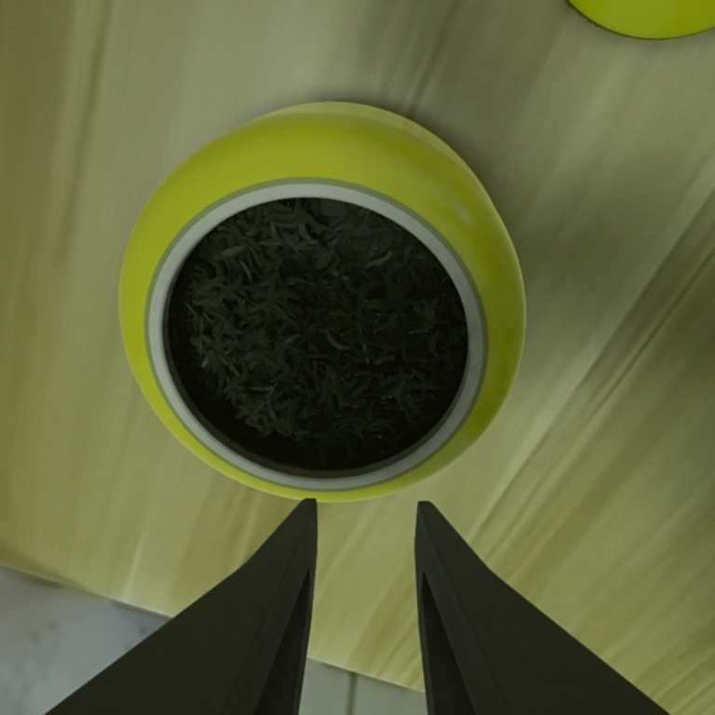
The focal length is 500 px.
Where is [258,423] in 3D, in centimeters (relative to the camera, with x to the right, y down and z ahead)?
(-3.4, 2.2, 16.8)

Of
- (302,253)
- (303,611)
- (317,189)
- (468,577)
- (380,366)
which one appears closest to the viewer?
(468,577)

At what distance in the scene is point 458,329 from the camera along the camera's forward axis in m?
0.152

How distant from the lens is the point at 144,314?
0.452 ft

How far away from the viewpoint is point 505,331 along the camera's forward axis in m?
0.136

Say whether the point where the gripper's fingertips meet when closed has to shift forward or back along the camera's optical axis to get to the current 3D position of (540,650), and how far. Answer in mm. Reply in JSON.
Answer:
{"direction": "back", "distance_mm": 56}

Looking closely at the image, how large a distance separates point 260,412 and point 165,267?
56 mm

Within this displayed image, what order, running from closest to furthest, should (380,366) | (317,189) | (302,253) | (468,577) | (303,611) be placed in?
(468,577)
(303,611)
(317,189)
(302,253)
(380,366)

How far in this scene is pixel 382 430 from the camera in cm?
17.6

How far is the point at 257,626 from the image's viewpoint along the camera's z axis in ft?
0.202

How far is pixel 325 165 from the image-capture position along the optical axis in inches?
4.69

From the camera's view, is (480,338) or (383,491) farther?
(383,491)

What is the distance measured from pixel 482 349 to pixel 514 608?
7.9 centimetres

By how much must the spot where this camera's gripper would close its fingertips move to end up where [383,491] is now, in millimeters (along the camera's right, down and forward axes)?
(6, 6, 48)

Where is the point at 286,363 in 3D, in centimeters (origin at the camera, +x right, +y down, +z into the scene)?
(-2.3, 0.2, 15.8)

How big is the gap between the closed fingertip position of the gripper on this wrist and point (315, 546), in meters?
0.013

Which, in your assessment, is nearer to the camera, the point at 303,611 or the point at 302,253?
the point at 303,611

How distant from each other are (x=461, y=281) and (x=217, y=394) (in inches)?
3.60

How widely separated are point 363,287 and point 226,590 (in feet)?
0.320

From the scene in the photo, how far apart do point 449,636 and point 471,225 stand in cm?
9.2

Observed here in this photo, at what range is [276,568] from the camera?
0.077 meters

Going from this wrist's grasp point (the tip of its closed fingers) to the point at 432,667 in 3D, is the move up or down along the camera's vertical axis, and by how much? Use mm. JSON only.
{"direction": "down", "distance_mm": 19}

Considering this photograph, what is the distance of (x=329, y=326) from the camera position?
0.157 metres

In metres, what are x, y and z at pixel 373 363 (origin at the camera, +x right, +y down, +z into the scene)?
(0.005, 0.002, 0.166)

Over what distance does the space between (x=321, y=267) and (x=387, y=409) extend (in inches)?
2.04

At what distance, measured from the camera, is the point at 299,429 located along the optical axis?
6.57 inches

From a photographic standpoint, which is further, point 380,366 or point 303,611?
point 380,366
